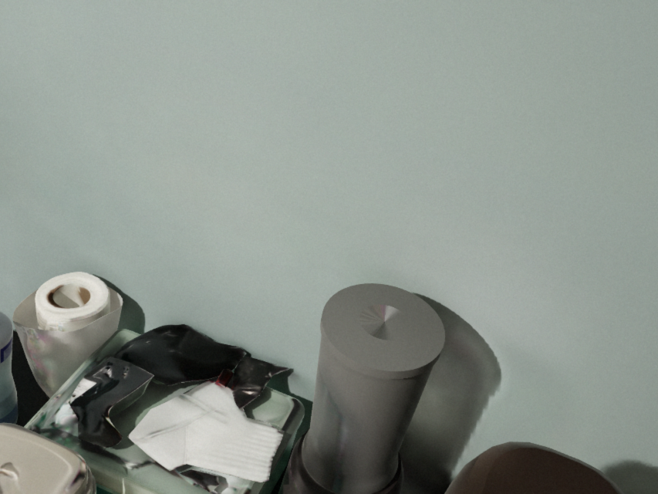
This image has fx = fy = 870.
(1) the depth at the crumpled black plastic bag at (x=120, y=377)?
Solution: approx. 123 cm
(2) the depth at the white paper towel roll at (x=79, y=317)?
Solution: approx. 127 cm
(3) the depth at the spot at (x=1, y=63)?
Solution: approx. 119 cm
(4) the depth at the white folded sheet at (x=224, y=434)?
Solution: approx. 120 cm
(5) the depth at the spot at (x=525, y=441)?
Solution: approx. 121 cm
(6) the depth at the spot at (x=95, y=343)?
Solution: approx. 130 cm
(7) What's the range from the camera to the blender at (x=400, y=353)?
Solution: approx. 99 cm
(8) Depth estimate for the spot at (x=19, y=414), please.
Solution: approx. 136 cm
